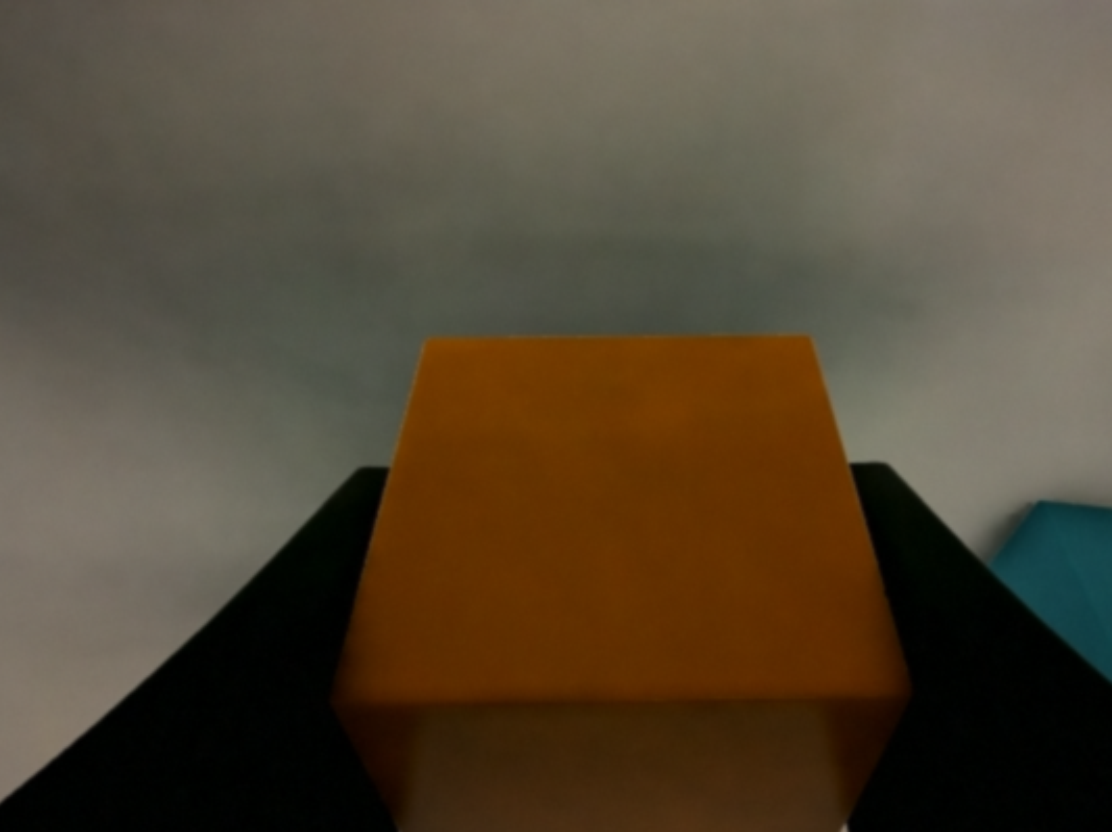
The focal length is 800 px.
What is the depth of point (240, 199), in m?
0.117
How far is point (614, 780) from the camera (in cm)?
6.4
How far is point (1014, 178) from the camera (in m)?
0.115
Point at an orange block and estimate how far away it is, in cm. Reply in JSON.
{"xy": [530, 632], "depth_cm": 5.8}
